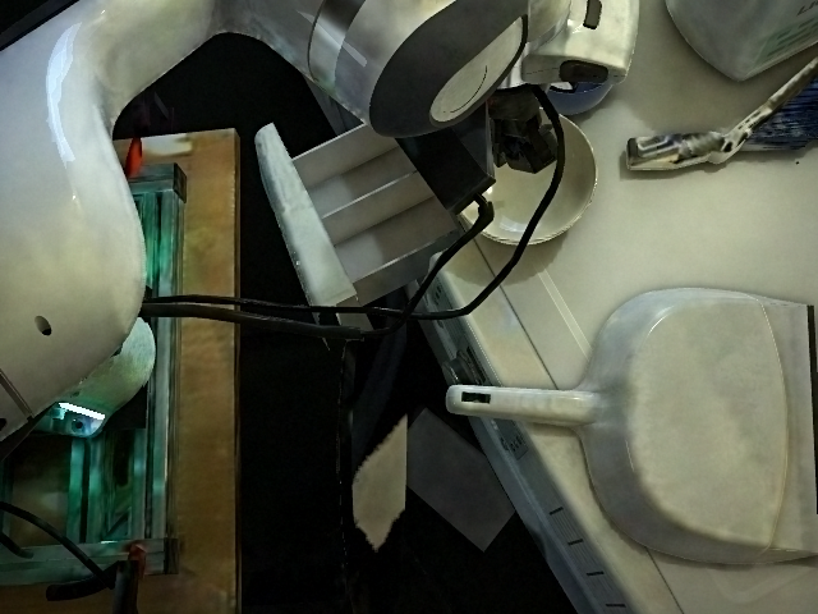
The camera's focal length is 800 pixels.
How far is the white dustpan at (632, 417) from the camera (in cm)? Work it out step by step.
Physical span ≈ 21.9 cm
Edge pixels: (632, 299), (632, 538)
Span in the image = 538 - 299 = 239 px
Depth = focal length × physical span / span in the image = 800 × 21.9 / 239 = 73.3 cm
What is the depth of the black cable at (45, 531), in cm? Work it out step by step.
Physical span ≈ 13.7 cm
Edge pixels: (6, 502), (109, 578)
Span in the image = √((109 - 6)² + (578 - 502)²) = 128 px
Depth = focal length × physical span / span in the image = 800 × 13.7 / 128 = 85.6 cm
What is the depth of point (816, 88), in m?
0.786
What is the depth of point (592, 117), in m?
0.836
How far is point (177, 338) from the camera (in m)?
0.984
